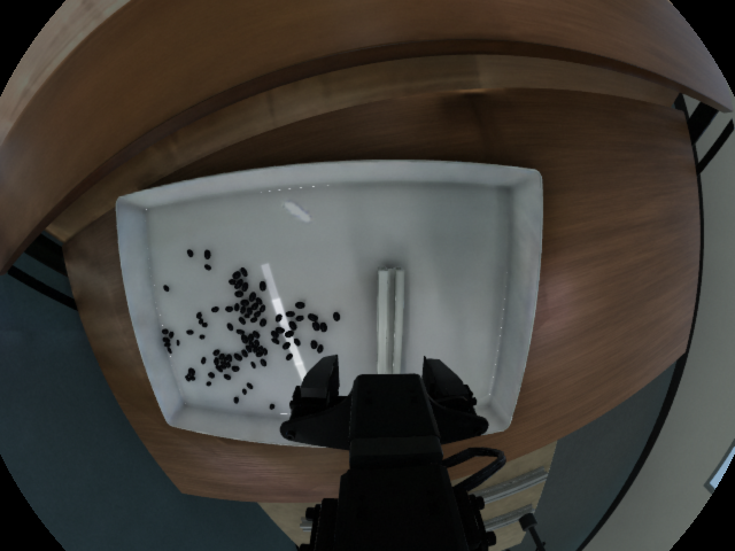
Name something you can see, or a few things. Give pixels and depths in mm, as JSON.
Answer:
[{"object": "silver aluminium profile bar", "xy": [392, 315], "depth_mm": 224}, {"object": "white tray", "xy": [453, 215], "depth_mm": 227}]

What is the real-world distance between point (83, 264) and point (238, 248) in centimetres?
25.3

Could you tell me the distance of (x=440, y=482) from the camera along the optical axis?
56 mm

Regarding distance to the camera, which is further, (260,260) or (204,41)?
(260,260)

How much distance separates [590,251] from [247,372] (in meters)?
0.38

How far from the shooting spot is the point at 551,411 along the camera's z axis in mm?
280

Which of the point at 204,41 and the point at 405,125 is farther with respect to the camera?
the point at 405,125

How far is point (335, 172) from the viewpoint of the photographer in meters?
0.20

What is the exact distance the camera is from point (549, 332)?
0.837ft

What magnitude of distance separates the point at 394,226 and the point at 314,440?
16.9cm

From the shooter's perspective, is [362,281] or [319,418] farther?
[362,281]

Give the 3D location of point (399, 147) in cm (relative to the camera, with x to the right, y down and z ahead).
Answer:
(2.6, -10.6, 21.7)

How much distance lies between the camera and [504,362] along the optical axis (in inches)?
9.71

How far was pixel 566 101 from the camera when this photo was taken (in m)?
0.20

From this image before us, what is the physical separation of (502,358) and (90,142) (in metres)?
0.38

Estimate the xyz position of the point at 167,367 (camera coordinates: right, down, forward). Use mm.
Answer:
(-223, 103, 247)

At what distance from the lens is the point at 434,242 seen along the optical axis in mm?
231

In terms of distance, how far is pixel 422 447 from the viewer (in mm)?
71
